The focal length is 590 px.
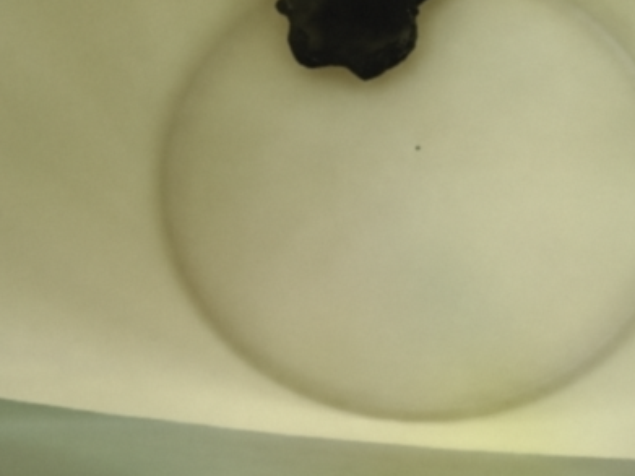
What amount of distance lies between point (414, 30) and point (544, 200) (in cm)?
8.8

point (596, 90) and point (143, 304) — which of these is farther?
point (596, 90)

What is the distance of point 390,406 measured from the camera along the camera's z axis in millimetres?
198

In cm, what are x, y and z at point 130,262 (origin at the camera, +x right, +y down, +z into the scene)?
(-5.4, 0.7, 18.0)

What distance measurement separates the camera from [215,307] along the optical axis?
219 millimetres

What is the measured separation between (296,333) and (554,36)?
16.7 cm

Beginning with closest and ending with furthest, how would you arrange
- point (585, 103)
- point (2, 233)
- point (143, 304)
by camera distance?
point (2, 233), point (143, 304), point (585, 103)

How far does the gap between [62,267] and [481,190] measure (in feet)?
0.50

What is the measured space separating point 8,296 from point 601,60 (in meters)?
0.24

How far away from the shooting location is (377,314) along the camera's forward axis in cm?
20.9

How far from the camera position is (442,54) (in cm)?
24.5

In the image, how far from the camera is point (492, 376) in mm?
197

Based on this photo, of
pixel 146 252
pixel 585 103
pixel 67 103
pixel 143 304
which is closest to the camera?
pixel 143 304

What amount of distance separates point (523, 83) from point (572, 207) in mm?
58

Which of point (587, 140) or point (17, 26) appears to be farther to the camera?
point (587, 140)

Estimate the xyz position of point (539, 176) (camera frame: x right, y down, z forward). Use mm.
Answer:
(87, -24, 220)

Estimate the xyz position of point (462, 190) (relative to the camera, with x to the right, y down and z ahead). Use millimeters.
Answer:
(56, -18, 222)

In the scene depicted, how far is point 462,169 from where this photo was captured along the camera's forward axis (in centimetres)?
22.5

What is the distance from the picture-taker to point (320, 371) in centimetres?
20.6

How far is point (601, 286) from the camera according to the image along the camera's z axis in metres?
0.20

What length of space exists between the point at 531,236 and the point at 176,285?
0.427ft

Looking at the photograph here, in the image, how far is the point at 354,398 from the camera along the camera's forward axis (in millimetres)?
201

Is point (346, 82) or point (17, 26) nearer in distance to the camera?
point (17, 26)
